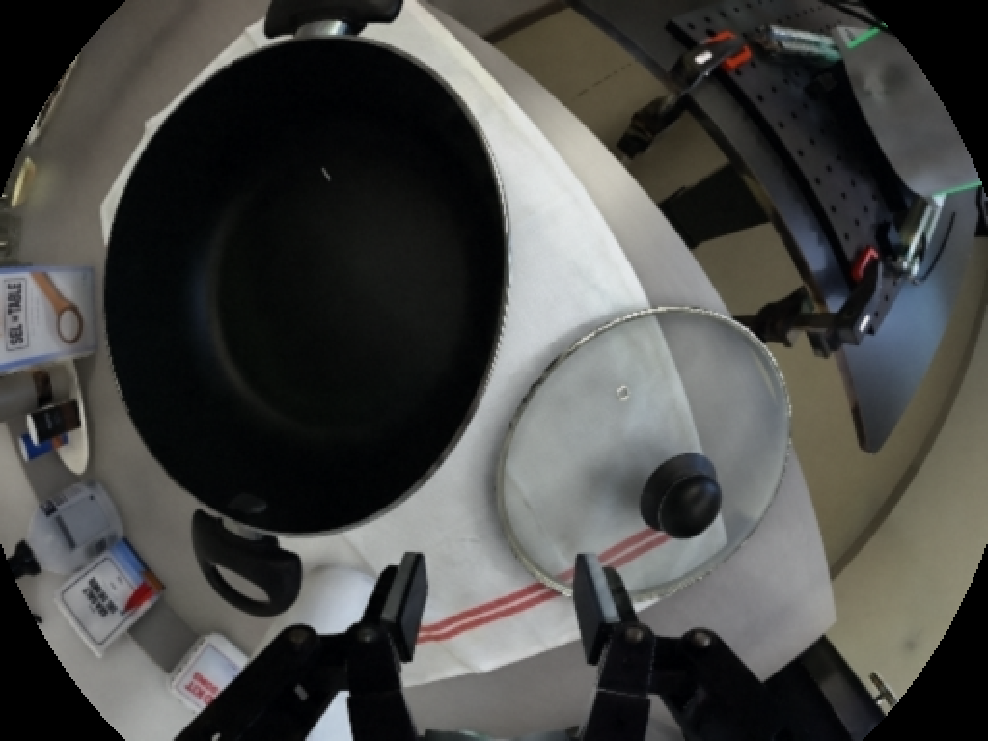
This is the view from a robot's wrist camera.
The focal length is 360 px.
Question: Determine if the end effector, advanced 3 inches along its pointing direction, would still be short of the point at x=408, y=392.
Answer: Yes.

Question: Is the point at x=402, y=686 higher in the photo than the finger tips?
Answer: No.

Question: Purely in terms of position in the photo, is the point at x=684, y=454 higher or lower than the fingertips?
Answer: Higher.

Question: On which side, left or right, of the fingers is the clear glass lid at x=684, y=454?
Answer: right

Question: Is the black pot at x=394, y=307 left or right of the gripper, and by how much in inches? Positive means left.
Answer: 2.6

